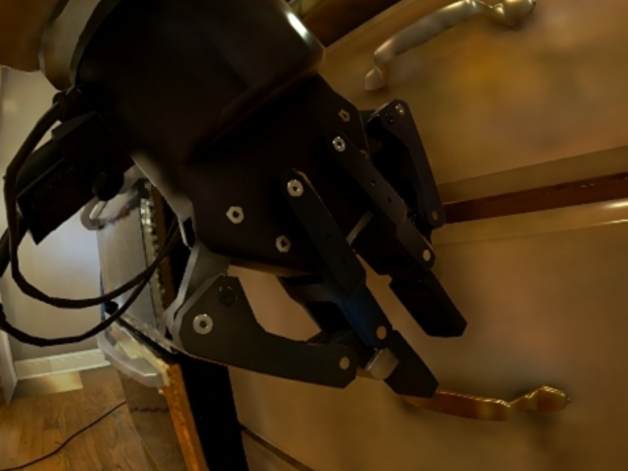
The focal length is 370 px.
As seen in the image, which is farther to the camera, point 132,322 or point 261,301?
point 132,322

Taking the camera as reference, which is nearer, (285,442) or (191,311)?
(191,311)

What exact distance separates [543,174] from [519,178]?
0.013 m

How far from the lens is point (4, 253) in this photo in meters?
0.122

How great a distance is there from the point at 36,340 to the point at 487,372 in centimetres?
23.7

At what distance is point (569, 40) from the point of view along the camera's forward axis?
130mm

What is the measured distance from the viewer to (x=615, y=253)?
0.418 ft

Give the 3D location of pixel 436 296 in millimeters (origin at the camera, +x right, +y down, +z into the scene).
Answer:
(51, 25, 147)

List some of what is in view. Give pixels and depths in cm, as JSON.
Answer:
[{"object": "oven door", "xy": [190, 466], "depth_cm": 45.4}]

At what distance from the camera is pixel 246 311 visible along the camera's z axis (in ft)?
0.319

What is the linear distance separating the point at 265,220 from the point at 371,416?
21.2 centimetres

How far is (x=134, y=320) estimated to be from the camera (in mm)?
627

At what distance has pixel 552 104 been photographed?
0.144 meters

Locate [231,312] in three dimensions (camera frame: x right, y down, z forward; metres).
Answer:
(-0.022, 0.020, 0.094)

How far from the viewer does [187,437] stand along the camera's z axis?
0.435m

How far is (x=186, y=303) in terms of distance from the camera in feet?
0.310

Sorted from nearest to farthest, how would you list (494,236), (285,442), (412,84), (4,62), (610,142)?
(4,62) < (610,142) < (494,236) < (412,84) < (285,442)

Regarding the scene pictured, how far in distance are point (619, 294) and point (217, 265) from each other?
167 mm
